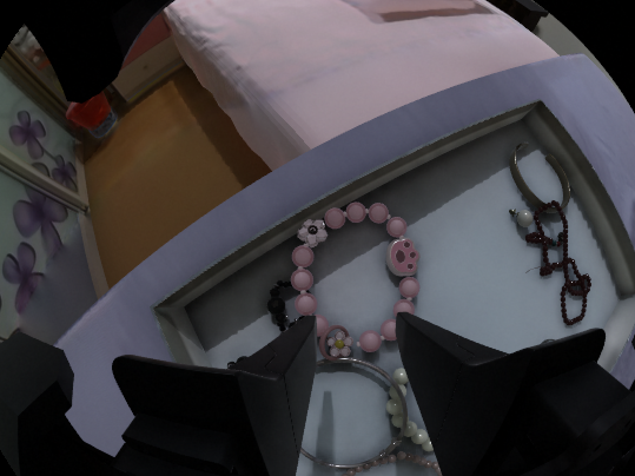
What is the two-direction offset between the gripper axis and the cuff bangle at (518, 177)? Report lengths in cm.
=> Right by 14 cm, up by 7 cm
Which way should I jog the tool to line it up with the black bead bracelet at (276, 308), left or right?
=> Left
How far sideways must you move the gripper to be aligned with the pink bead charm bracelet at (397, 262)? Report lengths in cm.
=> Right by 3 cm
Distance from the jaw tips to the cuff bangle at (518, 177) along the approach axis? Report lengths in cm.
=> Approximately 8 cm
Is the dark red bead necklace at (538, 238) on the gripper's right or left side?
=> Right
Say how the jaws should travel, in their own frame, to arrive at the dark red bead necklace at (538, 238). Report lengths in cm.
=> Right by 15 cm, up by 3 cm, forward by 6 cm
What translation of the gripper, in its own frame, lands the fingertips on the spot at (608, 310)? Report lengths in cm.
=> Right by 25 cm, down by 3 cm, forward by 3 cm
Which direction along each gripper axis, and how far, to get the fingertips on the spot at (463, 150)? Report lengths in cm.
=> Right by 9 cm, up by 9 cm, forward by 9 cm
